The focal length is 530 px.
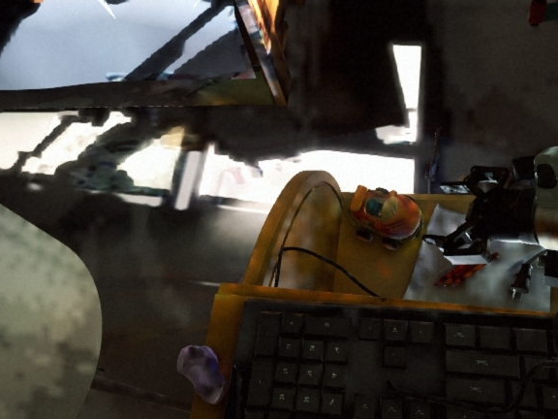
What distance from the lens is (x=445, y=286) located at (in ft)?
2.743

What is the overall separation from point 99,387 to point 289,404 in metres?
0.562

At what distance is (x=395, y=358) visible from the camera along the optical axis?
1.268 feet

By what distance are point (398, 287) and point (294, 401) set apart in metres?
0.502

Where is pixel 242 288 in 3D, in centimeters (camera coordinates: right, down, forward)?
(-3.2, 7.0, 46.6)

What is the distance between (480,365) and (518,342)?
1.26 inches

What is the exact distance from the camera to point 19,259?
0.496m

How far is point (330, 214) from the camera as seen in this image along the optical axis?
0.837 meters

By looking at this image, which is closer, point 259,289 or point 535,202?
point 259,289

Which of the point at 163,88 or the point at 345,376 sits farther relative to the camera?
the point at 163,88

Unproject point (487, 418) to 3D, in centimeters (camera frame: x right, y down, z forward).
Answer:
(14.2, 14.2, 35.6)

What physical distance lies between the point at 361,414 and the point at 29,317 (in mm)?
313

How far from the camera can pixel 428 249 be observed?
34.08 inches

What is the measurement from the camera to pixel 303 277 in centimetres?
67.3

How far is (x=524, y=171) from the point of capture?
1.546m

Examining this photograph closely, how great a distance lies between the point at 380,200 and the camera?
0.893 metres

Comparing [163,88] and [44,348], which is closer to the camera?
[44,348]

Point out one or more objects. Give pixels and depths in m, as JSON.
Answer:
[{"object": "orange toy car", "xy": [387, 209], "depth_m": 0.850}]
